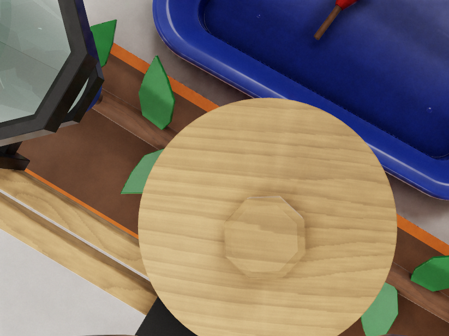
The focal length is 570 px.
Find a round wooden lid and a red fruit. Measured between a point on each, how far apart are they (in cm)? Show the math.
Round wooden lid: pixel (296, 206), depth ≈ 12.8 cm
Red fruit: pixel (335, 11), depth ≈ 34.1 cm
Offset across the image ≈ 12.2 cm
Depth offset = 34.1 − 12.8 = 21.3 cm
Total distance = √(offset across the image² + depth offset²) = √(12.2² + 21.3²) = 24.5 cm
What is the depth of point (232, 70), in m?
0.325
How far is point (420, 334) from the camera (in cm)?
31.5
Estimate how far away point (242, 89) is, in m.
0.326
